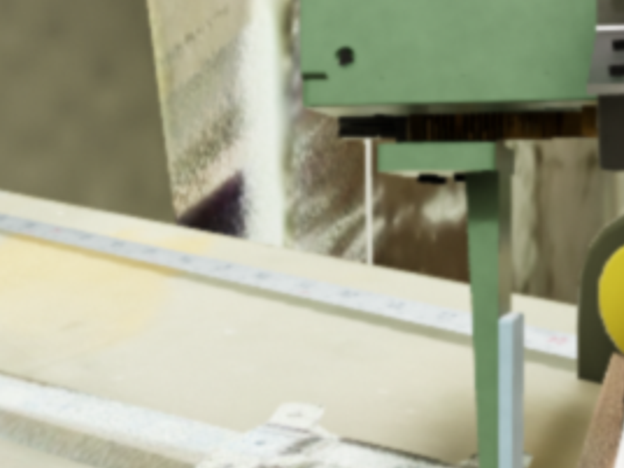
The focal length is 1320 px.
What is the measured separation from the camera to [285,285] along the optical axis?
1.839 ft

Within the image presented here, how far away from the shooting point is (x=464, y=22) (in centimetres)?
27.8

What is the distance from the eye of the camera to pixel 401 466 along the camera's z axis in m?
0.36

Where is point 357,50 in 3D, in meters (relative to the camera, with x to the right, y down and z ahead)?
(0.010, -0.040, 0.284)

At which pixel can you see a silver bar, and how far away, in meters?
[294,436], 0.386 meters

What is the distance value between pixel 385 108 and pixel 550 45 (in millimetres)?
39

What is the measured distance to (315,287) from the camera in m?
0.55

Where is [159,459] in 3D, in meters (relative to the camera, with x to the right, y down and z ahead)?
(-0.045, 0.067, 0.388)

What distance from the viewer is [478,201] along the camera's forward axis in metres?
0.29

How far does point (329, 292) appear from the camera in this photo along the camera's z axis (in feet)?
1.79

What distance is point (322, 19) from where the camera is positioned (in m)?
0.29

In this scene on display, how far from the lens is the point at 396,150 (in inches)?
11.21
